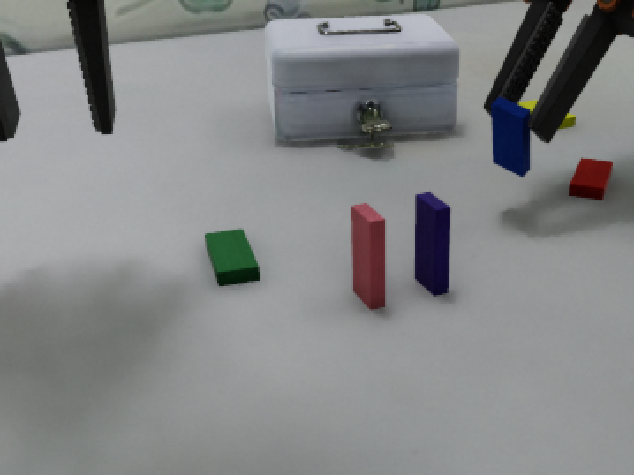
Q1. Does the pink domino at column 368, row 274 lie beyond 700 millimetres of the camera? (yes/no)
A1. no

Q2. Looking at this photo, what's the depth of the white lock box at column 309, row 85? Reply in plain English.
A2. From where the picture was taken, the white lock box at column 309, row 85 is about 570 millimetres away.

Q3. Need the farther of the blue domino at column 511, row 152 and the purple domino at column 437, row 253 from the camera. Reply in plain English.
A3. Out of the blue domino at column 511, row 152 and the purple domino at column 437, row 253, the one further from the camera is the blue domino.

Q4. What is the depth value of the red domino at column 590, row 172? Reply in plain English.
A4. Measured from the camera, the red domino at column 590, row 172 is 514 millimetres away.

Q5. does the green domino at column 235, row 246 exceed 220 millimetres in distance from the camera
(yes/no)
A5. yes

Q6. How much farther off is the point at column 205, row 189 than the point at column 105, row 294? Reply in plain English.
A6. From the camera, the point at column 205, row 189 is more distant than the point at column 105, row 294 by 103 millimetres.

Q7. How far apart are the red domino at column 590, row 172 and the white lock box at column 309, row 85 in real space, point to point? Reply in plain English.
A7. The segment joining the red domino at column 590, row 172 and the white lock box at column 309, row 85 has a length of 180 millimetres.

